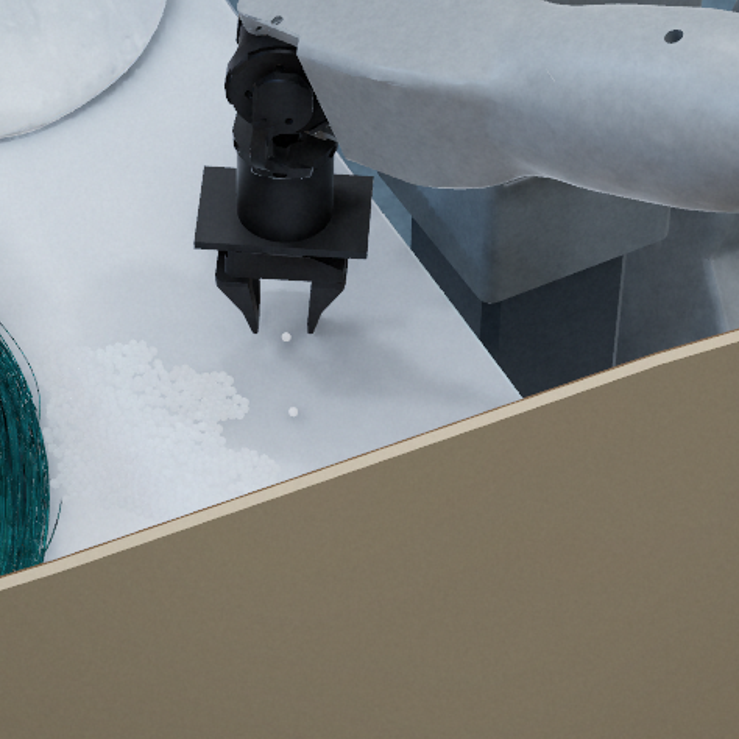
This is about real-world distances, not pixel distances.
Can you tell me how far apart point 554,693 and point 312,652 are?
13.4 cm

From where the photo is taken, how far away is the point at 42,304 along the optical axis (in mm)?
2146

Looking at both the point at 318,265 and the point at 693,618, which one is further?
the point at 318,265

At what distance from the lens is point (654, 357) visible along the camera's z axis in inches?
49.71

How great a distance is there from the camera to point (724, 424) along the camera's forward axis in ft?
4.270

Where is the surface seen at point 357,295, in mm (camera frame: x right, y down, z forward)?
(-7, -46, 2156)

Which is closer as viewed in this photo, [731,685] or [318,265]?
[731,685]

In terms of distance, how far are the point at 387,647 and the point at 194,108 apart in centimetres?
102.0

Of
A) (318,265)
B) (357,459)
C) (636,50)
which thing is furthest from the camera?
(318,265)

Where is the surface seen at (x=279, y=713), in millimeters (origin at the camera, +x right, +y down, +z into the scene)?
(-34, 129, 1300)

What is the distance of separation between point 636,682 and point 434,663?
4.41 inches

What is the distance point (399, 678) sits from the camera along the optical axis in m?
1.320

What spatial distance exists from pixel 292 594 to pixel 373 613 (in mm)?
43

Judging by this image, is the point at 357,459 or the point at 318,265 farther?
the point at 318,265

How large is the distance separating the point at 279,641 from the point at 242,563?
5.3 centimetres

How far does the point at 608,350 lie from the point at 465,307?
0.428 ft

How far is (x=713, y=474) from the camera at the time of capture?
132.1cm

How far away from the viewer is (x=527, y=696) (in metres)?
1.368

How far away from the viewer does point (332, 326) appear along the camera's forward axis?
2136mm

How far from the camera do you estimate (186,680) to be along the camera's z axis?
49.61 inches

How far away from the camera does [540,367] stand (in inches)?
99.95

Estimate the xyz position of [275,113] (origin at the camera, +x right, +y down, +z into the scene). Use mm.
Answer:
(-53, -144, 1939)

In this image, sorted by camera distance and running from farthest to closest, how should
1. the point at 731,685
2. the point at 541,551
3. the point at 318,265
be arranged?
the point at 318,265
the point at 731,685
the point at 541,551
